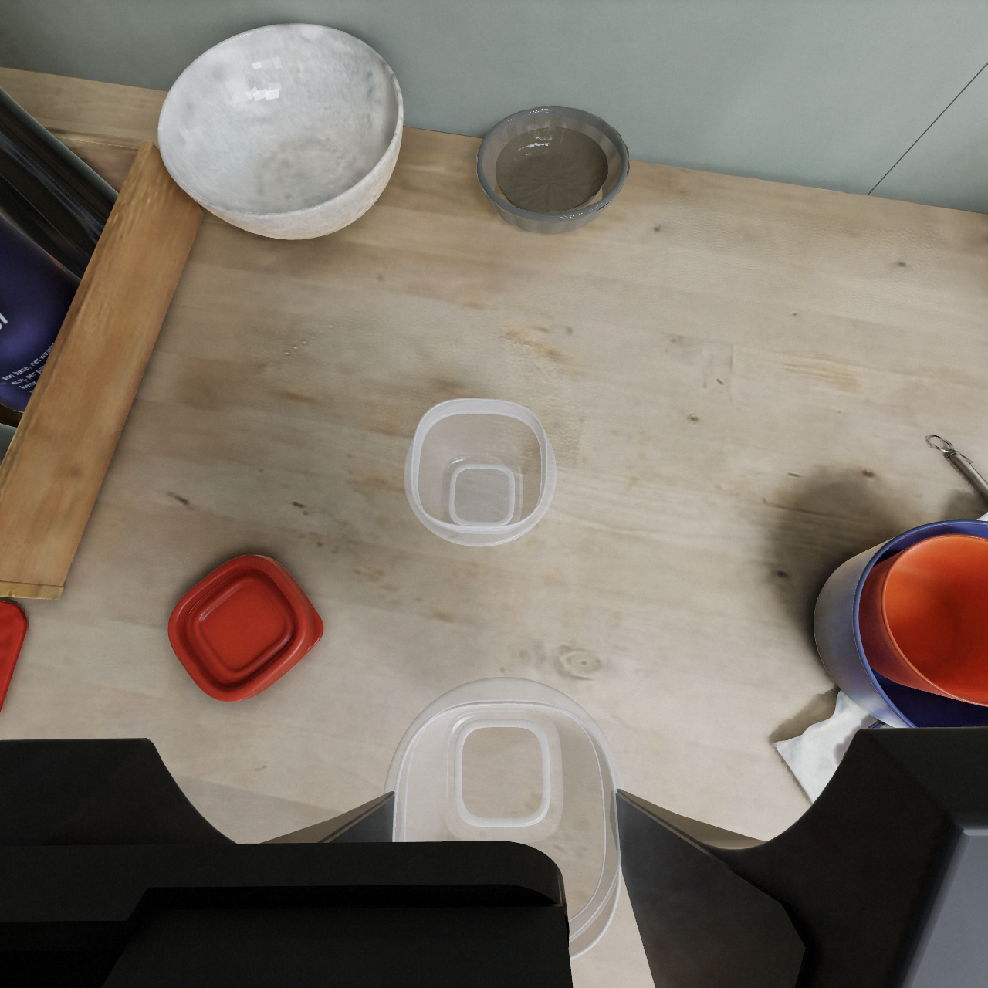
- Is the width of the small round dish above 4 centimeters? Write 1 for yes and 0 for no.
- 1
- Width of the white bowl please. Report lengths in centimeters.
- 14.9 centimeters.
- Does the clear lunchbox near x=484, y=482 measure wider than 5 centimeters across? Write 1 for yes and 0 for no.
- 1
- Camera-to-small round dish range, in centimeters?
- 33.2 centimeters.
- Is the white bowl nearer the camera than the red lid near x=221, y=634, or is it the reverse?
- The red lid.
